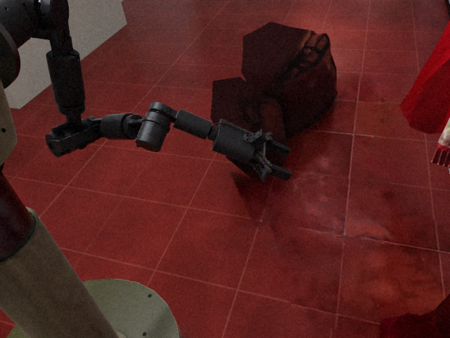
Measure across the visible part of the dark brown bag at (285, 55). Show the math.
Actual span ≈ 68.9 cm
Endpoints: (265, 25), (324, 113)
Span in the image = √((324 - 265)² + (113 - 25)²) = 106 px
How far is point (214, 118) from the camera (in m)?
1.868
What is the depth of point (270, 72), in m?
2.117
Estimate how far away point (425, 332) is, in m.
1.240
